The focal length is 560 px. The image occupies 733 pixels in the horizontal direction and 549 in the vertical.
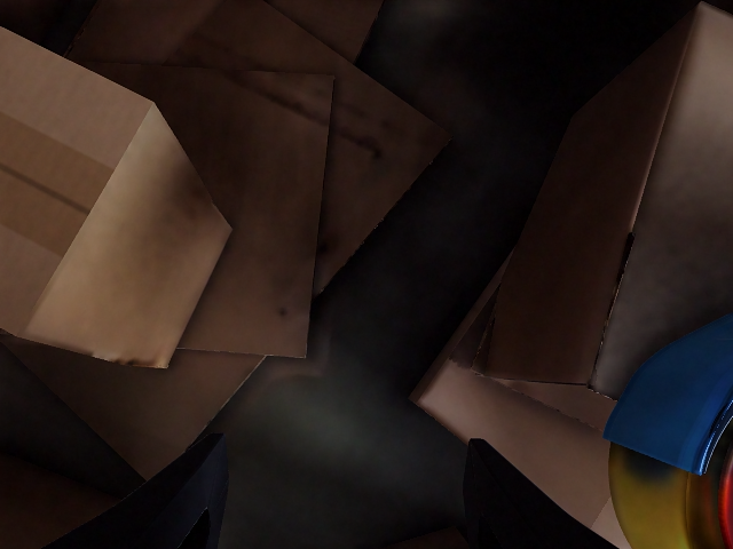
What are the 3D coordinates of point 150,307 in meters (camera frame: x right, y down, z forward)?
(-0.143, 0.022, 0.370)

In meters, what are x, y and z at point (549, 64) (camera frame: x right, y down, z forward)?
(0.175, -0.202, 0.535)

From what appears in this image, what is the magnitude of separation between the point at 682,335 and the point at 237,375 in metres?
0.319

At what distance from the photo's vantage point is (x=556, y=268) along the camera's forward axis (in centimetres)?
28.8

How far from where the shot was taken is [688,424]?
0.176 meters

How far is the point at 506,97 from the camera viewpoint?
52.7 cm

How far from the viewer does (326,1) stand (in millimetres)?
529

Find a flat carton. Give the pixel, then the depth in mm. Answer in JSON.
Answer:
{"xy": [380, 124], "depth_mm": 491}

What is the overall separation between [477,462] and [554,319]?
0.591 feet

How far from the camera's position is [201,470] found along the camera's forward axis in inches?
3.73

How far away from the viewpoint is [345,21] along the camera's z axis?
524 millimetres

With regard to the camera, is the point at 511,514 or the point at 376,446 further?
the point at 376,446

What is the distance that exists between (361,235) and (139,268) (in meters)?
0.189

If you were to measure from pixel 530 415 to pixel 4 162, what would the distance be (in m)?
0.322

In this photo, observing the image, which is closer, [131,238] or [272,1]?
[131,238]

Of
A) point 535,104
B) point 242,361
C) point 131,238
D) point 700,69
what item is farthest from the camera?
point 535,104

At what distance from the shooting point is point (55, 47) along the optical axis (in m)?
0.553

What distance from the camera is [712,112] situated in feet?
0.810
